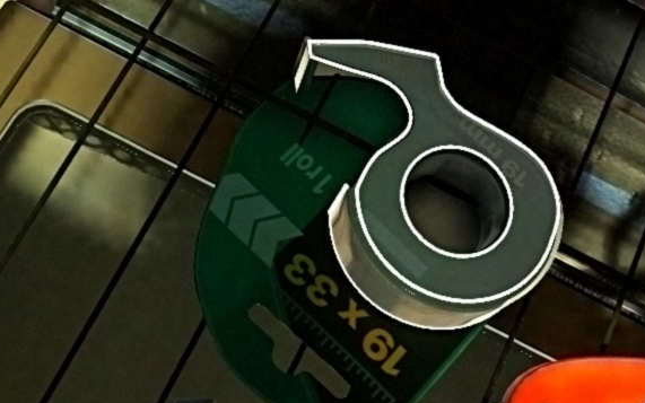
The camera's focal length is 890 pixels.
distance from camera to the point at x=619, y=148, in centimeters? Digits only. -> 36.6
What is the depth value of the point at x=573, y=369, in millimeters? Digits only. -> 250
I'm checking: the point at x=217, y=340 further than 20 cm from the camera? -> Yes
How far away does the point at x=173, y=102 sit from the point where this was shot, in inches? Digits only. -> 13.2
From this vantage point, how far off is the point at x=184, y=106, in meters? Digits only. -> 0.335
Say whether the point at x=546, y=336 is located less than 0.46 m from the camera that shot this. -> Yes
